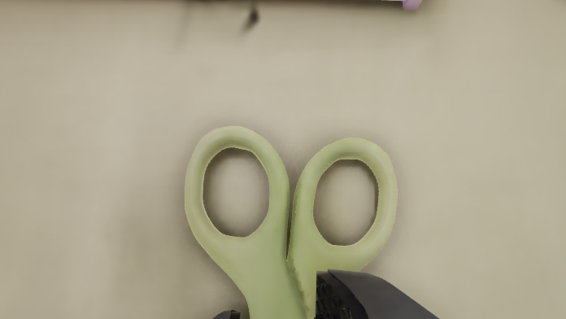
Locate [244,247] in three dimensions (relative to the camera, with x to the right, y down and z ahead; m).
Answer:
(-0.010, 0.024, 0.084)

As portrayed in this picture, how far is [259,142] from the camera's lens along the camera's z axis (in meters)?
0.092

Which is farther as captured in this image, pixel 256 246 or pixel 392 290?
pixel 256 246

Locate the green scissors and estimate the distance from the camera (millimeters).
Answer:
(271,298), 80 millimeters

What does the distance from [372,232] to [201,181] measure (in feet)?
0.170

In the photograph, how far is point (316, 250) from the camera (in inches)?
3.30

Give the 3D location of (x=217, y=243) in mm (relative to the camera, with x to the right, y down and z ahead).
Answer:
(-18, 23, 84)

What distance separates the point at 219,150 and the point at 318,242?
0.133 ft

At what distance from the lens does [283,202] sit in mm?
87

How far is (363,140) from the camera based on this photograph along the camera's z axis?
0.094 metres

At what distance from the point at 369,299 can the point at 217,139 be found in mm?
61

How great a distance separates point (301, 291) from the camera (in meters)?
0.083

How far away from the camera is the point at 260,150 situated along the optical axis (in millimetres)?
91

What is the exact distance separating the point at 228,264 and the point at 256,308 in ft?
0.044

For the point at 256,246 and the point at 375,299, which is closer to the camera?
the point at 375,299

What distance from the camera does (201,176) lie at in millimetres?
91

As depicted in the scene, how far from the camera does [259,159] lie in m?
0.093
